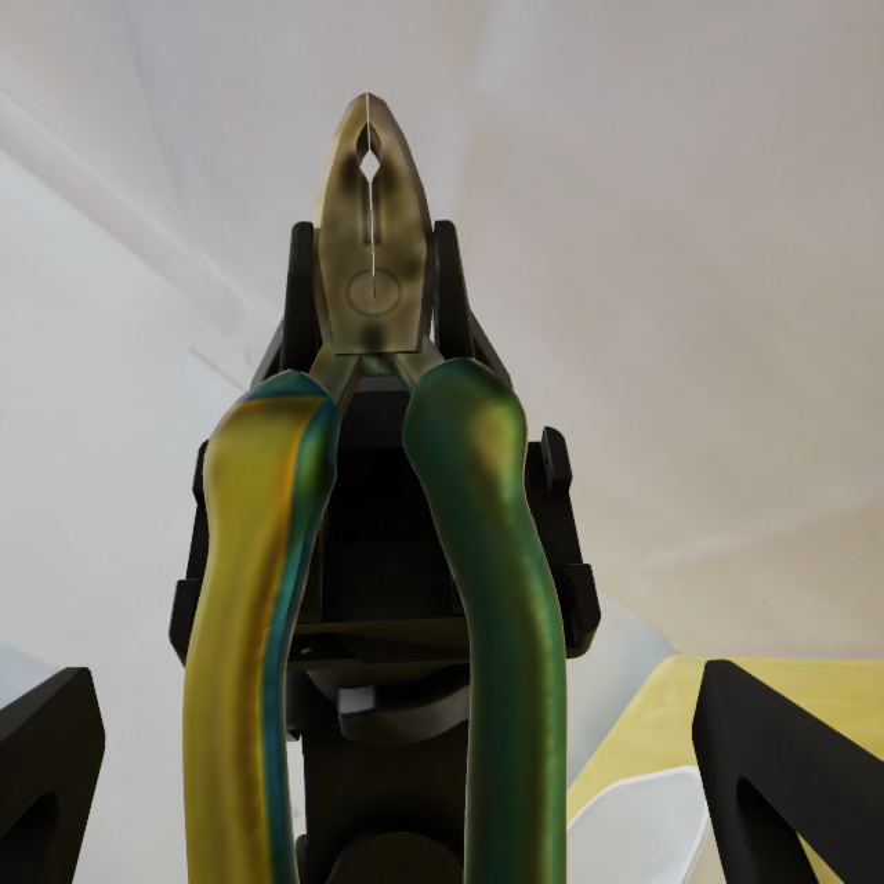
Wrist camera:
| hand lateral shift for pixel column 381, row 187 | left 0.003 m |
| pre-approach end effector alignment for pixel column 301, row 488 | left 0.016 m; up 0.016 m |
| end effector to pixel column 410, row 741 axial | 0.085 m |
